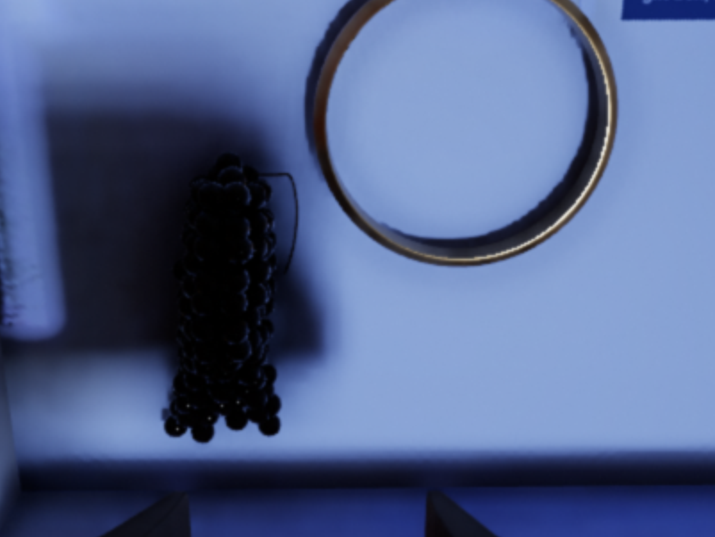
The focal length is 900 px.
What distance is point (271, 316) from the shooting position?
21.5 cm

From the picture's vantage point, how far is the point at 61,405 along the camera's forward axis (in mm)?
222

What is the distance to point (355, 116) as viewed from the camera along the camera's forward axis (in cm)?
20.0

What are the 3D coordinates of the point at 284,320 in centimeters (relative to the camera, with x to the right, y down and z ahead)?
(-1.8, 1.2, 21.6)

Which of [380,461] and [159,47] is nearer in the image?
[159,47]

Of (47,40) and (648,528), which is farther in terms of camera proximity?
(648,528)

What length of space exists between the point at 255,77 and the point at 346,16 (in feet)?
0.077

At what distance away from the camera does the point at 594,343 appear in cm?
22.0

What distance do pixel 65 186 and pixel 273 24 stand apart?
0.060 metres

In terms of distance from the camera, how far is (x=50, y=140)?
20.0cm

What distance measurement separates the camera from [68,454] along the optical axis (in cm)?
22.7

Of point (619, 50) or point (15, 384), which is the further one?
point (15, 384)

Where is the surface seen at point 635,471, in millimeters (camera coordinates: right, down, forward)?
(71, 52, 232)

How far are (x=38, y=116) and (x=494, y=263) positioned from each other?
10.8 centimetres

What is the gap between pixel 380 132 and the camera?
0.201 meters

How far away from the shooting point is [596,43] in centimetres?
18.8

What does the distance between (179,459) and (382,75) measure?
4.26 inches
